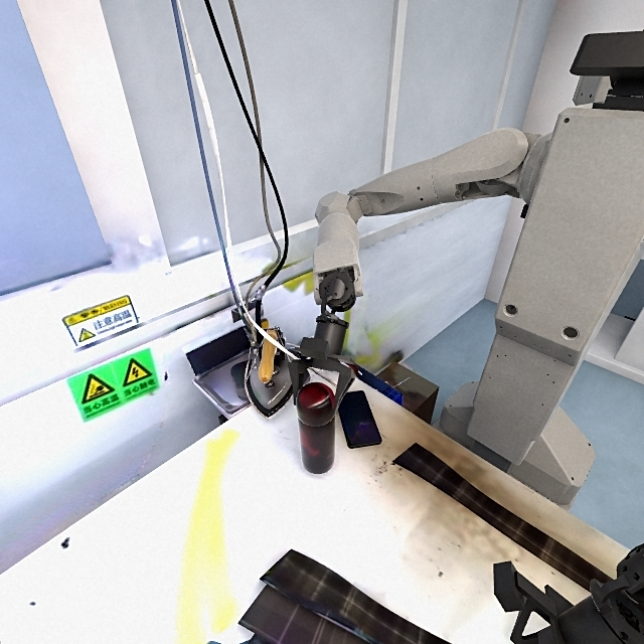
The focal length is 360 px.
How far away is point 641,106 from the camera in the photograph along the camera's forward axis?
1.783 feet

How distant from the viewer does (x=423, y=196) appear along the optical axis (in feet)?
2.931

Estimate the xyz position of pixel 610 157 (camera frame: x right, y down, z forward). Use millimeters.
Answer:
(464, -265, 584)

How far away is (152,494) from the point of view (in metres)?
0.702

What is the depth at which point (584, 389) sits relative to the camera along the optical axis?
6.476 feet

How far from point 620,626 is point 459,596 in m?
0.255

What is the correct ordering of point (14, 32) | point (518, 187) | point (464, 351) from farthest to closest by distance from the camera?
1. point (464, 351)
2. point (518, 187)
3. point (14, 32)

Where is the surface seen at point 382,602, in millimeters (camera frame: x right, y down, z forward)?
(94, 431, 558)

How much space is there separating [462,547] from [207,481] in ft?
1.589

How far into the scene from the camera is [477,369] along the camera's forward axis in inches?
83.11

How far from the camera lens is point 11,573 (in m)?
0.593

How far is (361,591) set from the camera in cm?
56.4

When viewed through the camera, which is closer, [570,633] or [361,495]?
[570,633]

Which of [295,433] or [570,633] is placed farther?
[295,433]

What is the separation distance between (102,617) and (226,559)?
0.187m

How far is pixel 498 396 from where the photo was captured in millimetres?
992

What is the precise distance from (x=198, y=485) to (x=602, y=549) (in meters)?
0.730
